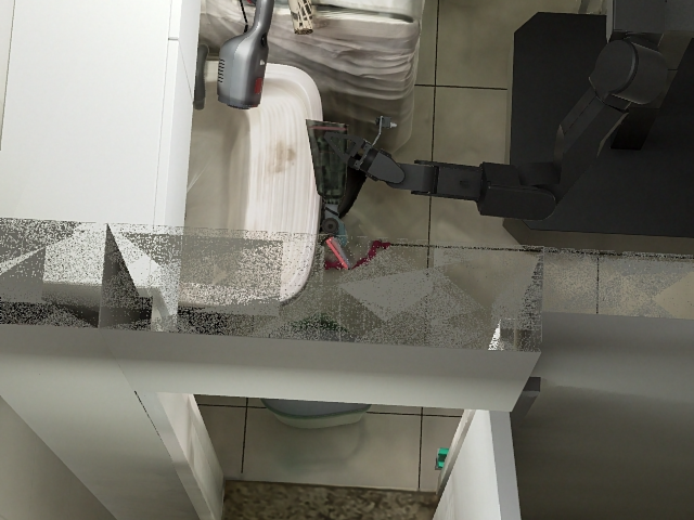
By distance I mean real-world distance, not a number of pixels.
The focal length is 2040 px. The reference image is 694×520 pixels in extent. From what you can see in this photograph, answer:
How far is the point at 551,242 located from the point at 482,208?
37.70 inches

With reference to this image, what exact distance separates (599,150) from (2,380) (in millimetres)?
1673

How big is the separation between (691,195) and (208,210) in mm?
1282

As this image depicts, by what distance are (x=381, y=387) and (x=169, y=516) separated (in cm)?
203.6

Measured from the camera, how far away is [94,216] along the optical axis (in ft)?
10.864

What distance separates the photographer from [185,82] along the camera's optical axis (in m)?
3.557

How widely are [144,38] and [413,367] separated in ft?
2.588

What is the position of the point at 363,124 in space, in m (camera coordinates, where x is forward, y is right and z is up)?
(5.332, 0.044, 0.357)

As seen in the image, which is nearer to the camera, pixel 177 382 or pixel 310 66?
pixel 177 382

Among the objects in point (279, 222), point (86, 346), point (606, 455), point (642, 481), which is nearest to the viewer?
point (86, 346)

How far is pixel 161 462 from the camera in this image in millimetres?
4125

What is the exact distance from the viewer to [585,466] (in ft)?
14.011

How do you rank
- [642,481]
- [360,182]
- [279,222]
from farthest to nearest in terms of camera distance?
[360,182], [279,222], [642,481]

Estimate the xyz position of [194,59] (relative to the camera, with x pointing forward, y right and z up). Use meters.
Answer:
(3.700, -0.277, 0.366)

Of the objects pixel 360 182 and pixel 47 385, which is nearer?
pixel 47 385

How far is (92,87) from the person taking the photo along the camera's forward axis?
132.42 inches

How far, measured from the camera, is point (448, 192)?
449.9cm

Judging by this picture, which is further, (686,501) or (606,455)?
(686,501)

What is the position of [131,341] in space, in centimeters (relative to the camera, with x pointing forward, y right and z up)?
(291.5, -30.8, -11.7)

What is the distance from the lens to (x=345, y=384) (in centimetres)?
315.1

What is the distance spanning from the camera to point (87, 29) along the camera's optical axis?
11.113 feet

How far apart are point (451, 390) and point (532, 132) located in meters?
2.310

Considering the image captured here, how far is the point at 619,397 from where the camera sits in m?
3.459
